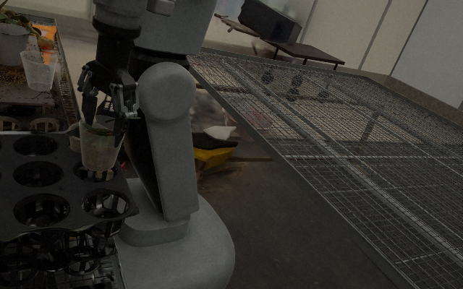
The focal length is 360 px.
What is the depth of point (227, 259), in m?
1.166
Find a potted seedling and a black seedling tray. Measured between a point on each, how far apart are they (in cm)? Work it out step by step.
Potted seedling: at (98, 153), depth ≈ 58.9 cm
Black seedling tray: at (43, 182), depth ≈ 64.0 cm
Gap in the image plane ≈ 12.7 cm
Depth gap = 64.0 − 58.9 = 5.1 cm
Total distance = √(gap in the image plane² + depth gap²) = √(12.7² + 5.1²) = 13.7 cm
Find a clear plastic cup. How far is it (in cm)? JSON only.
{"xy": [41, 66], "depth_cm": 78.8}
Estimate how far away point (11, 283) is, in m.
0.509
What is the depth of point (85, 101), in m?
0.598
